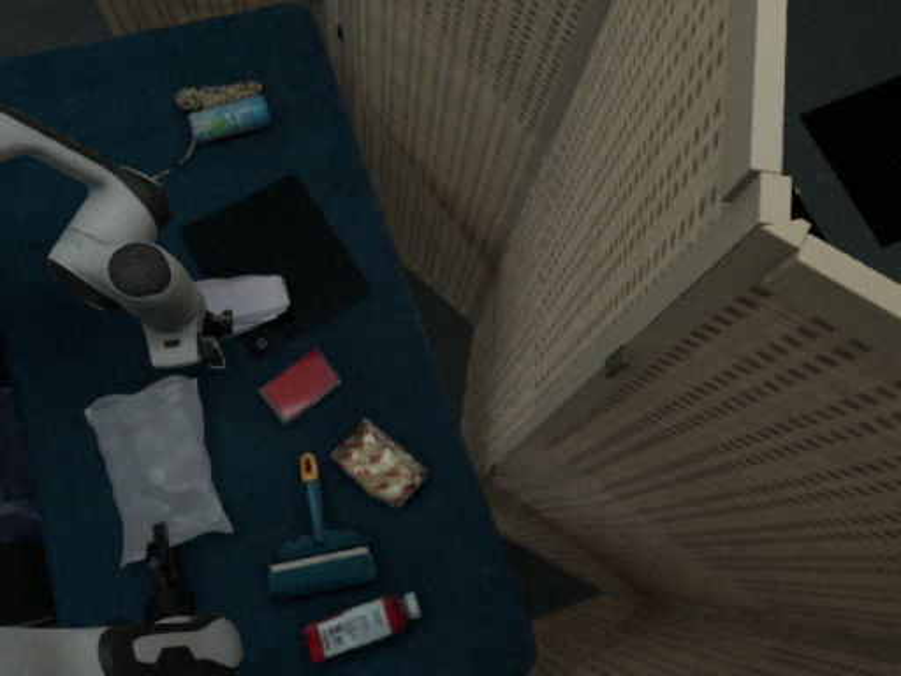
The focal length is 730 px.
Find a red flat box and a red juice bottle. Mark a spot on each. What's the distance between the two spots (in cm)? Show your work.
Red flat box: pixel (312, 368), depth ≈ 129.7 cm
Red juice bottle: pixel (382, 611), depth ≈ 115.0 cm
Offset across the image ≈ 40.3 cm
Depth offset = 129.7 - 115.0 = 14.7 cm
Straight-line distance = √(offset across the image² + depth offset²) = √(40.3² + 14.7²) = 42.9 cm
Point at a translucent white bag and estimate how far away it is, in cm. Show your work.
Pixel: (150, 477)
Edges: (138, 392), (175, 544)
Apparent size = √((175 - 138)² + (544 - 392)²) = 156 px
Physical size ≈ 26.2 cm
Depth = focal length · physical size / apparent size = 730 · 26.2 / 156 = 122.6 cm
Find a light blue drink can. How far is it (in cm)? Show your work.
Pixel: (240, 115)
Edges: (192, 129), (267, 108)
Apparent size = √((267 - 192)² + (129 - 108)²) = 78 px
Physical size ≈ 14.4 cm
Depth = focal length · physical size / apparent size = 730 · 14.4 / 78 = 134.8 cm
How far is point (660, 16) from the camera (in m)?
0.602
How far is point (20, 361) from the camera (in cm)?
126.2
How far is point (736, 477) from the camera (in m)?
0.661
